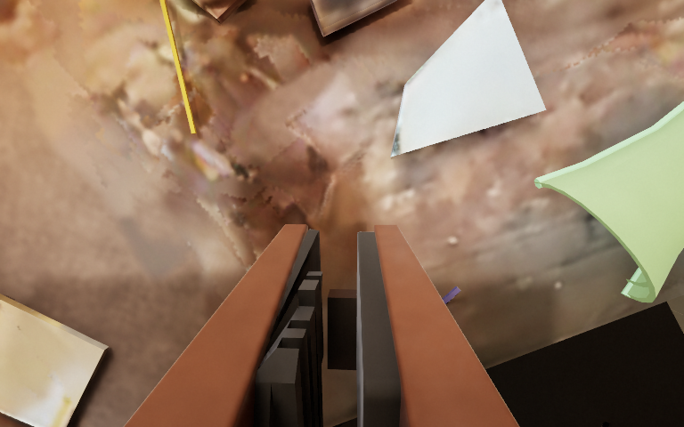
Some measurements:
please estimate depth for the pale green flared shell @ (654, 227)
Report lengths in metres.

about 0.079 metres

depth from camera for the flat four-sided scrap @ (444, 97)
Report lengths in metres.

about 0.088 metres

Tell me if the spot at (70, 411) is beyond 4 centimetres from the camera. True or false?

true

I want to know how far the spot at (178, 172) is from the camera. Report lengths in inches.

about 3.8 inches

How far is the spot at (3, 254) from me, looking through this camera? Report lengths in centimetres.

about 10.0 centimetres

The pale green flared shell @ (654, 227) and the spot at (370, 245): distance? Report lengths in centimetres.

about 7.3 centimetres

